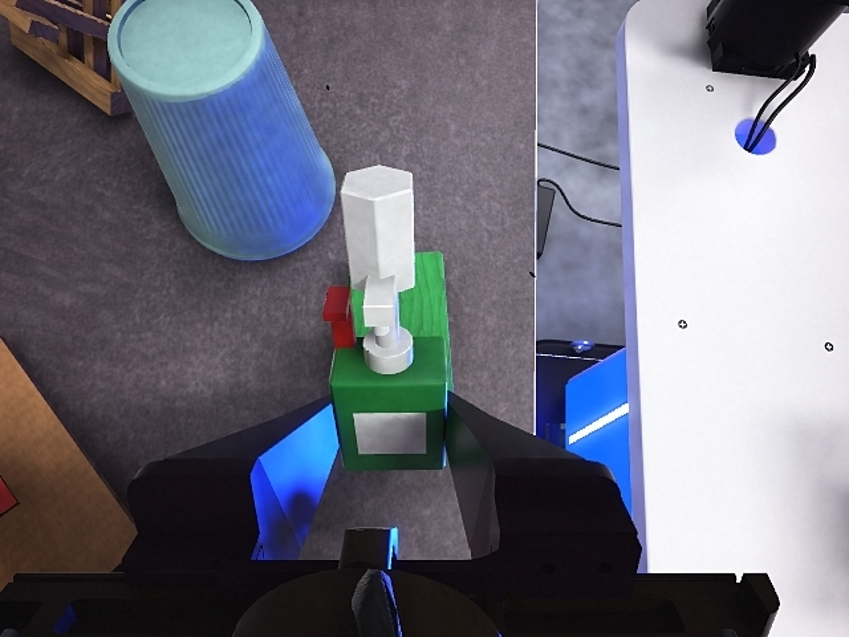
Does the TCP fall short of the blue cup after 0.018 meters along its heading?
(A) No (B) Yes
B

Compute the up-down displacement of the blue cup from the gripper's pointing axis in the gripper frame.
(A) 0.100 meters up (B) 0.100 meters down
A

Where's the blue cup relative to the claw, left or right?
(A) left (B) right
A

